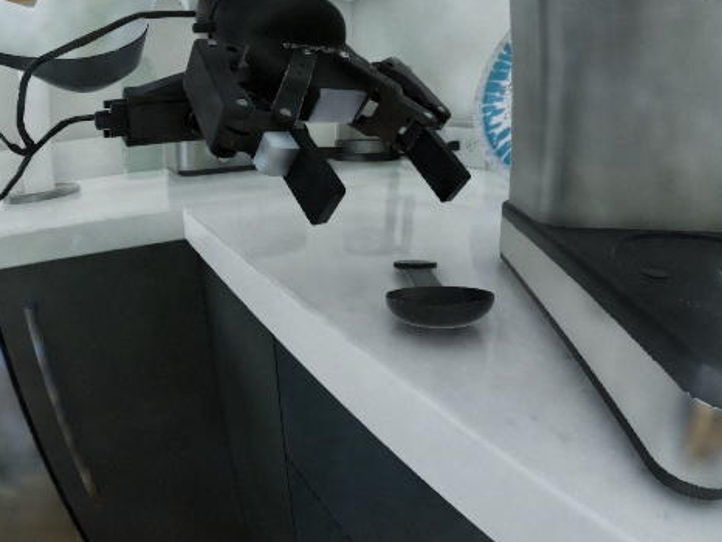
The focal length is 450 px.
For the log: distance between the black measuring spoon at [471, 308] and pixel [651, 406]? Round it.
9 centimeters.
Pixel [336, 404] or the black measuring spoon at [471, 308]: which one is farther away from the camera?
Pixel [336, 404].
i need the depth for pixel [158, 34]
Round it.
99 centimeters.
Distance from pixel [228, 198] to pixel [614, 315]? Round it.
53 centimeters.
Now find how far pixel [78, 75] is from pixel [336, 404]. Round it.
30 centimeters.
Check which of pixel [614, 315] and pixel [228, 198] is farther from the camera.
Pixel [228, 198].
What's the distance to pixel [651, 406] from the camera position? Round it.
11 centimeters.
